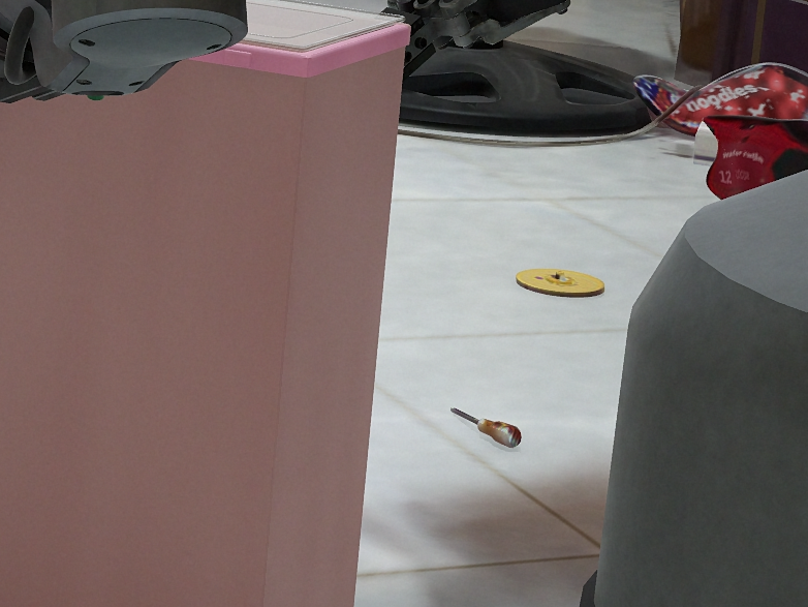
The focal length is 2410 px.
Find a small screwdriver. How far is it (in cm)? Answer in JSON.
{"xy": [502, 432], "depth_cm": 143.3}
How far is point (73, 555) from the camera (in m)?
1.023
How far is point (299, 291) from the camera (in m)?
0.967
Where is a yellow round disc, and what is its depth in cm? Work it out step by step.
Pixel: (527, 280)
Opposite edges: (515, 278), (604, 287)
Apparent span = √((604 − 515)² + (287 − 278)²) = 89 px
True span ≈ 6.7 cm
Distance from the camera = focal length × true span ÷ apparent span = 2410 × 6.7 ÷ 89 = 181.4 cm
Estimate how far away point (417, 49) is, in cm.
107.0
